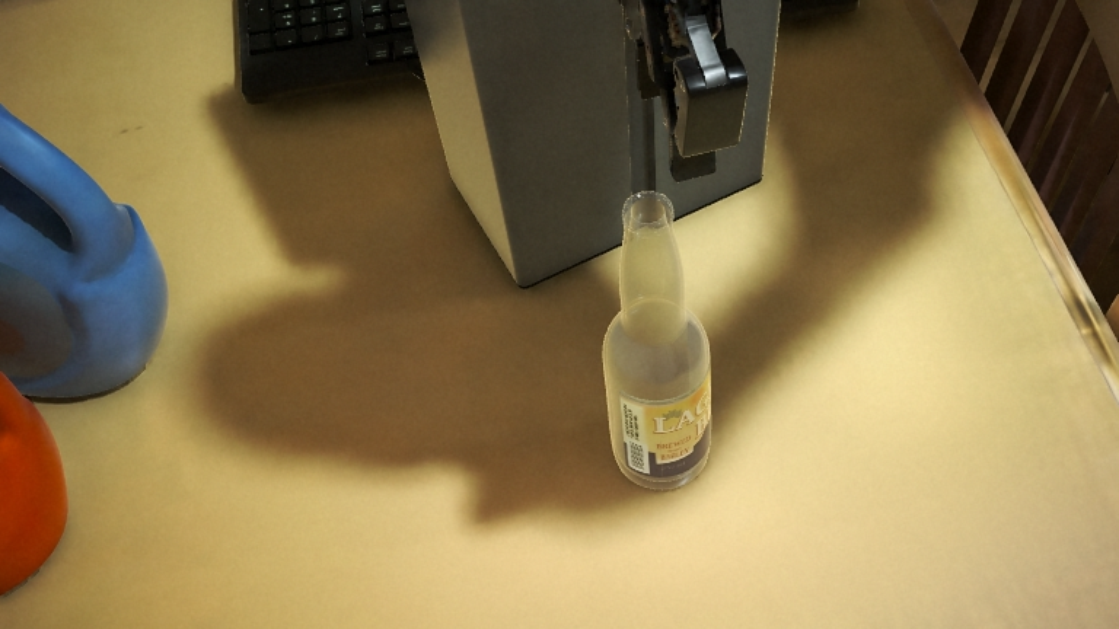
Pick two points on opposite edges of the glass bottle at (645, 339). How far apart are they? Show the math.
True size ≈ 5.8 cm
Endpoints: (605, 339), (707, 339)
Apparent size = 707 − 605 = 102 px
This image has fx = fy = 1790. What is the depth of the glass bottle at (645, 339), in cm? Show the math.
Distance from the camera = focal length × true size / apparent size = 1790 × 5.8 / 102 = 101.8 cm
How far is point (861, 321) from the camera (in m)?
1.153
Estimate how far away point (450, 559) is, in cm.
107.5
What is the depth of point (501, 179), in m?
1.086
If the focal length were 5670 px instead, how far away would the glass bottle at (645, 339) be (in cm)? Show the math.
Distance from the camera = focal length × true size / apparent size = 5670 × 5.8 / 102 = 322.4 cm
